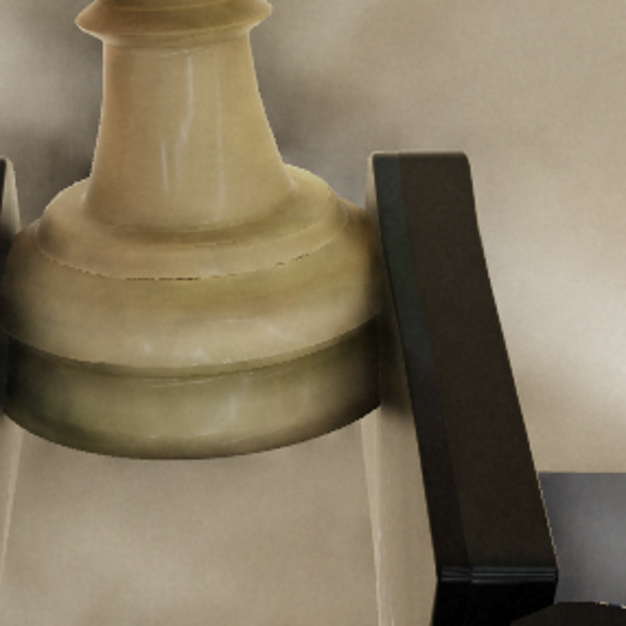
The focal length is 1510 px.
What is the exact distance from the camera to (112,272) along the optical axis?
0.10 m

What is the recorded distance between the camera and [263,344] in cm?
9.3

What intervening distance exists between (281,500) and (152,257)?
0.166ft

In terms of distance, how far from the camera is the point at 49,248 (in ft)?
0.32

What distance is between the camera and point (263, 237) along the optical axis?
95 millimetres

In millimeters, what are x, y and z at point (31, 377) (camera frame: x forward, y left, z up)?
(99, 18, -4)

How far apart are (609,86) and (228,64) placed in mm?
39

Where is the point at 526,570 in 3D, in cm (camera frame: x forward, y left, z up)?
(8.1, -1.1, -1.3)

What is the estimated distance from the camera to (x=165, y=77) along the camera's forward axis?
9.4cm

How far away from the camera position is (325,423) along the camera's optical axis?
97mm

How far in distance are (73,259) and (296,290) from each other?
15mm

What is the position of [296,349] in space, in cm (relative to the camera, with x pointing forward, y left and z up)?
(9.4, 0.1, -0.2)

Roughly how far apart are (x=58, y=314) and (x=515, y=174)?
0.05 meters

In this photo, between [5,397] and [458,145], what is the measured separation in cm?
4.4

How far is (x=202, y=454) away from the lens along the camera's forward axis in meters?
0.09

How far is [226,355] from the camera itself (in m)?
0.09

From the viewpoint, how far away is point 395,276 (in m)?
0.10
